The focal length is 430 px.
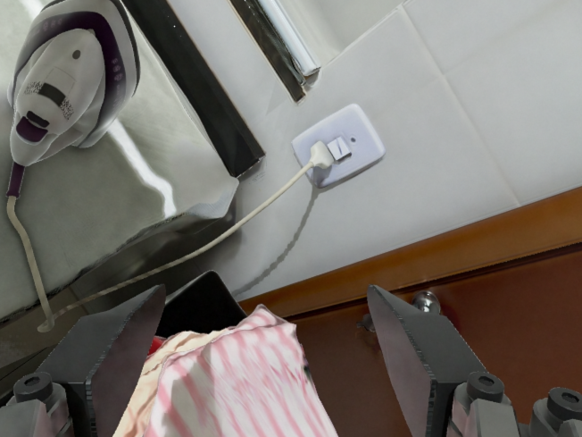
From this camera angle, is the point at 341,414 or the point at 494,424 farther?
the point at 341,414

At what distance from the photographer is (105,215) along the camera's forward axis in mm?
513

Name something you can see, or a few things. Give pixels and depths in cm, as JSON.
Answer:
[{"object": "white wall socket", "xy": [368, 148], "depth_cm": 53.5}, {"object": "cream power cord", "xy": [322, 153], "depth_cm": 55.3}]

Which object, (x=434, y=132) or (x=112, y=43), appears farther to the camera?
(x=434, y=132)

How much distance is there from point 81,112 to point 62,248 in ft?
0.569

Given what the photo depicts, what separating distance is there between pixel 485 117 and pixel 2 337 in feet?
4.165

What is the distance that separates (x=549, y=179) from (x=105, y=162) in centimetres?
51.4

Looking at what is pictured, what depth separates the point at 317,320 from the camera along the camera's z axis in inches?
29.35

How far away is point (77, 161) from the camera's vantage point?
51.4 centimetres

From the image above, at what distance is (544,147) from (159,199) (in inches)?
17.97

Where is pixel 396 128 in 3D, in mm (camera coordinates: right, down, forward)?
(126, -108, 510)

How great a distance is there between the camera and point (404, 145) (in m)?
0.514

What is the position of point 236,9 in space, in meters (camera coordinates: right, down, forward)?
(-0.073, -0.276, 0.553)

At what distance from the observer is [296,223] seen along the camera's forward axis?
2.185ft

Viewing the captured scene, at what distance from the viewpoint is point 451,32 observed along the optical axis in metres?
0.434

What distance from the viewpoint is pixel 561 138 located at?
42.6 centimetres

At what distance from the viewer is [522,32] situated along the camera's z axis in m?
0.403

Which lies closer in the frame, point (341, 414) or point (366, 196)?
point (366, 196)
